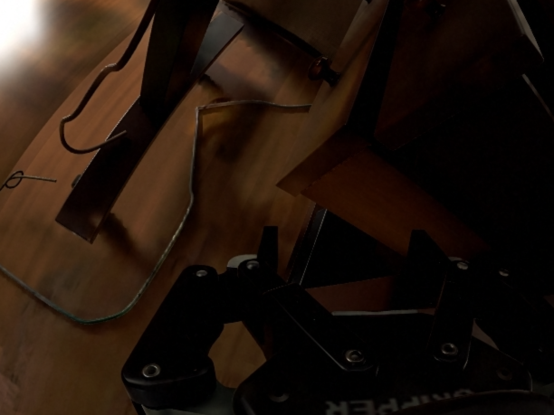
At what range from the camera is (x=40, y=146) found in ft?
1.823

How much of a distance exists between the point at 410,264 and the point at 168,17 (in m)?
0.400

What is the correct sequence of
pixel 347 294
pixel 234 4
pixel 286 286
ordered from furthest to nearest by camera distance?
pixel 234 4
pixel 347 294
pixel 286 286

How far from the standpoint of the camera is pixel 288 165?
25.3 cm

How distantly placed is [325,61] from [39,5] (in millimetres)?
917

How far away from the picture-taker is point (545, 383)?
0.063m

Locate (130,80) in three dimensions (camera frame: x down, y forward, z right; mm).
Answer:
(-303, 685, -348)

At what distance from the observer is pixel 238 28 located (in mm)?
708

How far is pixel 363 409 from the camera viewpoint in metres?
0.062

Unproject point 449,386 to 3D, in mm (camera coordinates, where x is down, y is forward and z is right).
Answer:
(44, 64, 43)

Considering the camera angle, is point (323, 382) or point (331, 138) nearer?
point (323, 382)

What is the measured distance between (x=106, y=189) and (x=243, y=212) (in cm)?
30.8

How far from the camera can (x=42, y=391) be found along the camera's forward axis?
42.8 centimetres

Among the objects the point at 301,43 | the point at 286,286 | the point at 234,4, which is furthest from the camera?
the point at 301,43

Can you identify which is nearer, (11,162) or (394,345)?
(394,345)

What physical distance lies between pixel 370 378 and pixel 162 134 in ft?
2.319

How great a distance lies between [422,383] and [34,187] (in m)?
0.706

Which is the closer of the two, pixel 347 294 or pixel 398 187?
pixel 398 187

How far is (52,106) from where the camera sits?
1.922 feet

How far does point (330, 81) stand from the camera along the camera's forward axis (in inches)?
10.04

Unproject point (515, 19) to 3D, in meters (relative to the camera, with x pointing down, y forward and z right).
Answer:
(-0.081, 0.095, 0.099)

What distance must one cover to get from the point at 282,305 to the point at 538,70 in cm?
54.3

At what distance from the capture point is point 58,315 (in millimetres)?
489
